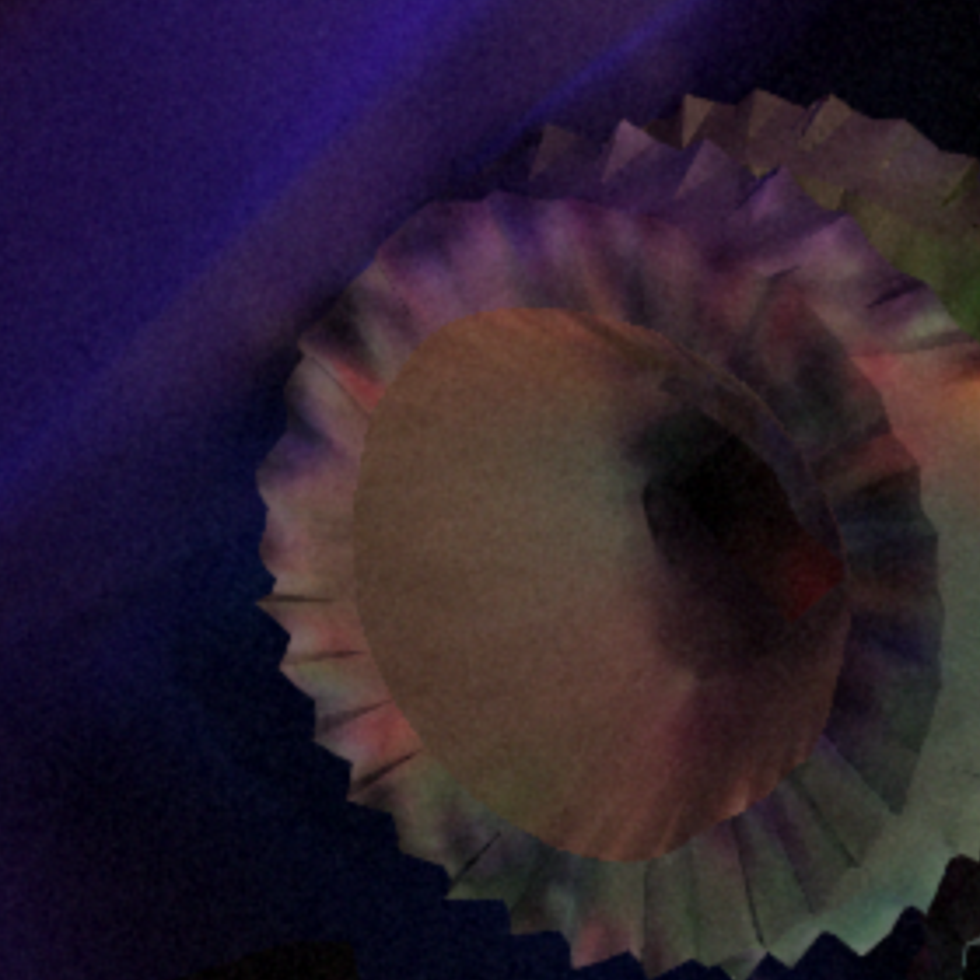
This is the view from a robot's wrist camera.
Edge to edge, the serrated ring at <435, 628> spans 6.1 cm.
